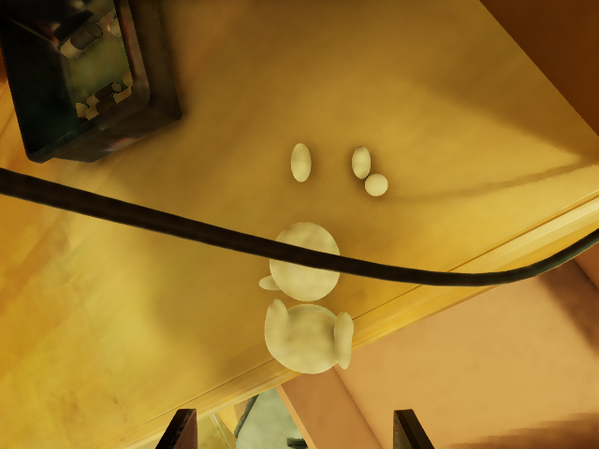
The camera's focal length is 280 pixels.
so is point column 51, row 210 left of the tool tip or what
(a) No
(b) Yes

(b)

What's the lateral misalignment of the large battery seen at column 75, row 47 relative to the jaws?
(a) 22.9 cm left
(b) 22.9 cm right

(a)

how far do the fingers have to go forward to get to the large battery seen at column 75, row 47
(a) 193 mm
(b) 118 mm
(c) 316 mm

(a)

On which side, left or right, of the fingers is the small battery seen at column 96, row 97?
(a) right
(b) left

(b)

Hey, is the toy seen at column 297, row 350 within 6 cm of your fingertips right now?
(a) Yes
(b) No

(a)

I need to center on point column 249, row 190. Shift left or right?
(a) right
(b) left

(b)

